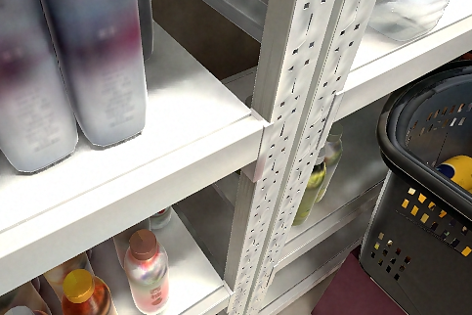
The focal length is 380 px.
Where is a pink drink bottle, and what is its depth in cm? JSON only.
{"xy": [151, 293], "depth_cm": 56.8}
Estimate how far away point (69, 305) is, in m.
0.485
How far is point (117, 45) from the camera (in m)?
0.277
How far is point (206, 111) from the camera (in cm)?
38.2
